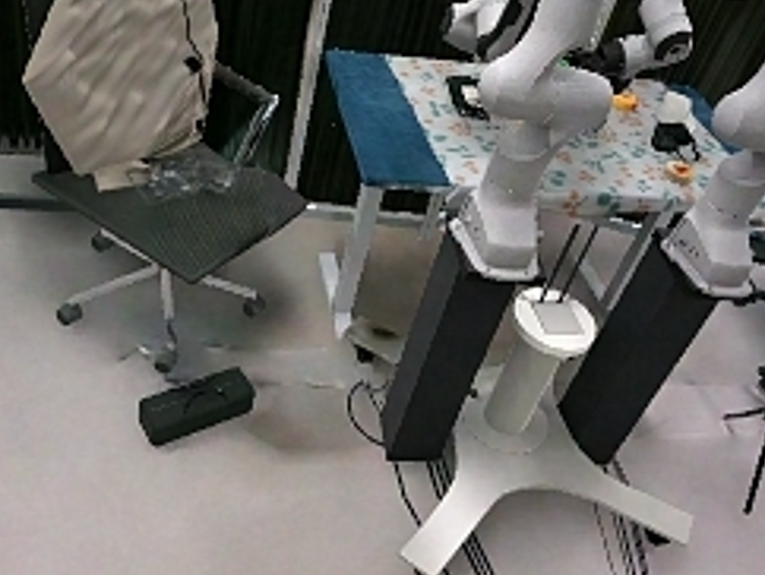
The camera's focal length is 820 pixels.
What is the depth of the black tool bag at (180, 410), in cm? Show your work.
True size: about 28.3 cm
Endpoints: (141, 426), (249, 384)
Size in the image = sqrt((249 - 141)^2 + (426 - 384)^2) = 116 px
Depth = focal length * true size / size in the image = 820 * 28.3 / 116 = 200.1 cm
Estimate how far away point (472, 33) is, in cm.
184.1
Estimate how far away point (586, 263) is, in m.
2.923
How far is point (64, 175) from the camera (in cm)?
204.2
